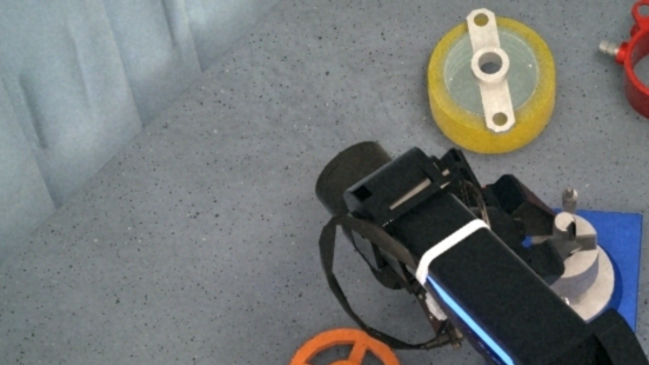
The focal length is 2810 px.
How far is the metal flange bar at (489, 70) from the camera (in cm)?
242.1
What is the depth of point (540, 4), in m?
2.433
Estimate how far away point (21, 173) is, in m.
2.365
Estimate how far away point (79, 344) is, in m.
2.335
